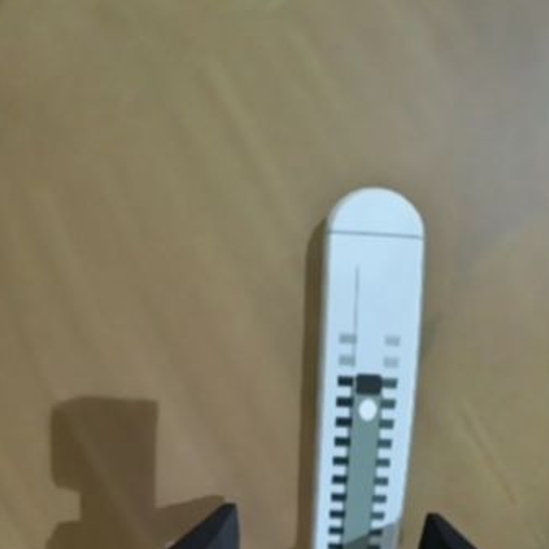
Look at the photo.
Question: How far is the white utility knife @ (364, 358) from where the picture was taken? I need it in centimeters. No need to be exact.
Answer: around 9 centimeters

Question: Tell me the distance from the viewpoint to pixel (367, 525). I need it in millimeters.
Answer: around 92 millimeters

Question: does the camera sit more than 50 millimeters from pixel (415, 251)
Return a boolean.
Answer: true

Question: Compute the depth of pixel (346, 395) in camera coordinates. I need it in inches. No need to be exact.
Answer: around 4 inches

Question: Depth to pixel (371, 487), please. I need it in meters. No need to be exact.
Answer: around 0.09 meters

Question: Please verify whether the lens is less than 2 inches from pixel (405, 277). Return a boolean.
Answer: false

